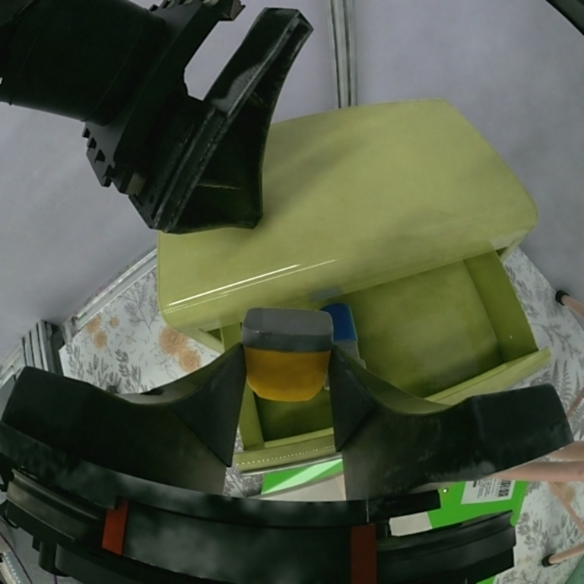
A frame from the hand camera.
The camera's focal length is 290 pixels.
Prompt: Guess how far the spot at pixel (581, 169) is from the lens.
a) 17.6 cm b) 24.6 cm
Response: a

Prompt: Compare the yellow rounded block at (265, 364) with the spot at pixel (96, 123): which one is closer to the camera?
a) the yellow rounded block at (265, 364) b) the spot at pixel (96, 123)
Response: b

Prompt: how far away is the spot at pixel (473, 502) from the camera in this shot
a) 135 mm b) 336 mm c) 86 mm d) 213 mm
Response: d

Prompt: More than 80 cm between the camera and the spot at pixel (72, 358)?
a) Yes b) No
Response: b

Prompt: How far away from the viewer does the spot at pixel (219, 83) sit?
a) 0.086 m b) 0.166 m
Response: a

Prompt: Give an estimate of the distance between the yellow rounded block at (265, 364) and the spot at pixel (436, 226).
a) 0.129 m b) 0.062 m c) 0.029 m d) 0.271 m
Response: a

